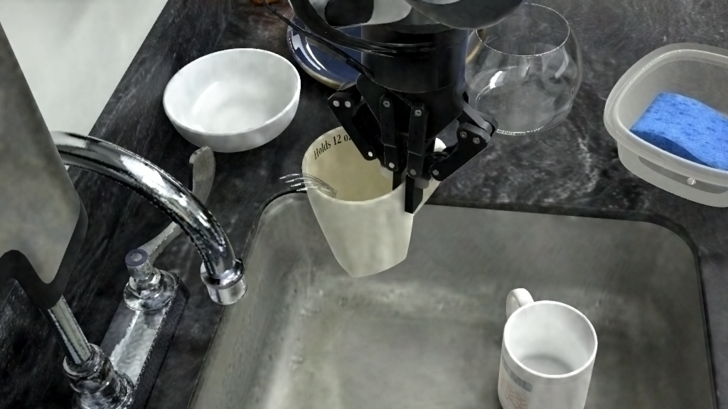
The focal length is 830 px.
- What's the as-the-crow-flies distance from the white mug located at <553, 363> to point <607, 365> (millimeters)? Answer in JSON.
- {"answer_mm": 54}
- Is the faucet handle located at <136, 263> further back in the scene than the white mug located at <553, 363>? Answer in JSON.
- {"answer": false}
- Tell me the distance from the viewpoint to the clear plastic fork located at <303, 177>. In millimeters, please. Answer in JSON.
- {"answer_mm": 625}
- I'd like the distance from the camera to the white bowl located at <267, 92>. In millimeters, please. Answer in JSON.
- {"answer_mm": 881}
